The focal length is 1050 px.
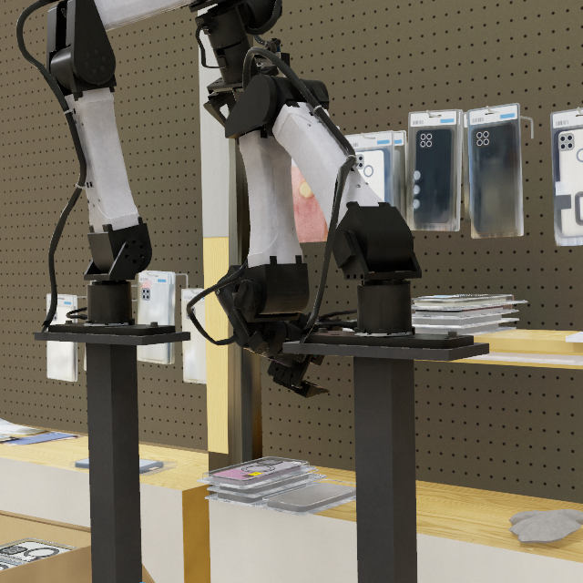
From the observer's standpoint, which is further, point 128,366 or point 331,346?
point 128,366

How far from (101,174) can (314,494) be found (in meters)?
0.60

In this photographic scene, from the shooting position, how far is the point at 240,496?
1655 mm

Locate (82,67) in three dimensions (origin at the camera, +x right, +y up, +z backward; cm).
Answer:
(-28.1, 30.0, -140.7)

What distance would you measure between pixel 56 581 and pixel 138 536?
0.15 metres

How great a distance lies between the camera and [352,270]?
1.19 m

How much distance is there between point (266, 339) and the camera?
4.618 ft

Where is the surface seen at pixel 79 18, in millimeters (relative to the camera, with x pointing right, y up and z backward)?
(-284, 366, -1403)

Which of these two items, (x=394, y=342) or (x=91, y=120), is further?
(x=91, y=120)

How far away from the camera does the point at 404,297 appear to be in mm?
1181

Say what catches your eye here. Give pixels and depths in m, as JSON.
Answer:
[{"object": "clear pack", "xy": [426, 304], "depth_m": 1.521}, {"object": "grey cloth", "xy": [526, 520], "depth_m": 1.433}]

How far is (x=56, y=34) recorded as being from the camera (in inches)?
57.06

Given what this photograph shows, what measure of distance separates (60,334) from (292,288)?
35.4 centimetres

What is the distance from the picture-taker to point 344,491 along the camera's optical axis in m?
1.67

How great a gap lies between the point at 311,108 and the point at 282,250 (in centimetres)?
18.9

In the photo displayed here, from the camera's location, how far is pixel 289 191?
4.593 ft

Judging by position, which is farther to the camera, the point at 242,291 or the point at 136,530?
the point at 136,530

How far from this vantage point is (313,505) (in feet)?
5.25
